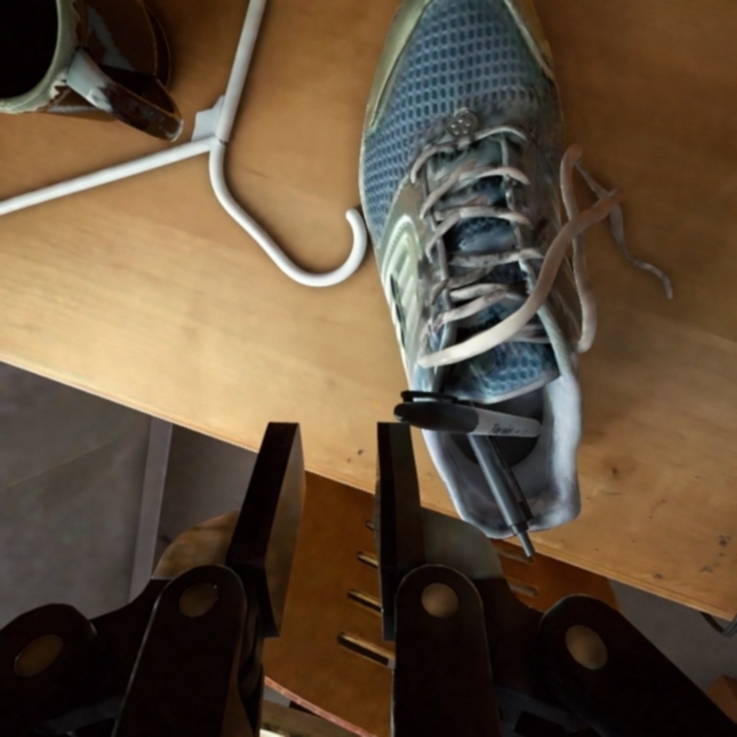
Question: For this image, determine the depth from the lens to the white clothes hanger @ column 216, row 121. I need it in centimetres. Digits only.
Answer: 25.8

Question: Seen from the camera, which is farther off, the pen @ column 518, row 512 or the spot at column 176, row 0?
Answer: spot at column 176, row 0

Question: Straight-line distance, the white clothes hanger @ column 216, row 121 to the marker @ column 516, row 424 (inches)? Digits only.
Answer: 9.2

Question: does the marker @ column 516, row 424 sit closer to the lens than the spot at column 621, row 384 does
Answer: yep

